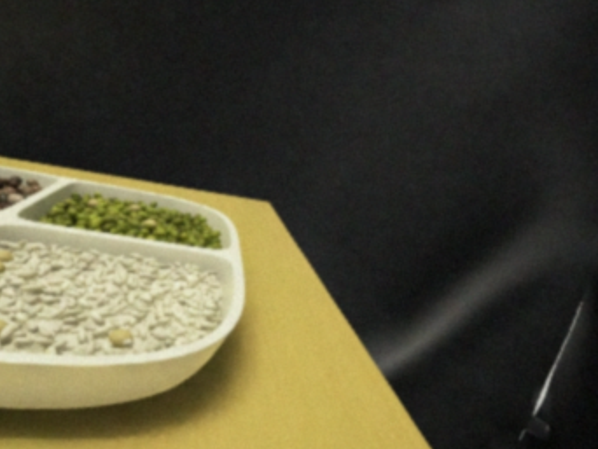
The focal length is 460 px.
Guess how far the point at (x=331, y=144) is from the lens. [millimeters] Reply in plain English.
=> The photo places the point at (x=331, y=144) at a depth of 447 mm.
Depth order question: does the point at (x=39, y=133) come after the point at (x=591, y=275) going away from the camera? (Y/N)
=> N.
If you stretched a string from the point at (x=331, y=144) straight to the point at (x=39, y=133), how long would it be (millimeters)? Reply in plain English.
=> Between the point at (x=331, y=144) and the point at (x=39, y=133), the distance is 309 mm.
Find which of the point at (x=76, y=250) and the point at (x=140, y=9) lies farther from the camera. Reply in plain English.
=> For the point at (x=76, y=250) versus the point at (x=140, y=9), the deeper object is the point at (x=140, y=9).
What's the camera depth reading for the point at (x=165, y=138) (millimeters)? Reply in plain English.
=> Looking through the camera, the point at (x=165, y=138) is about 480 mm away.
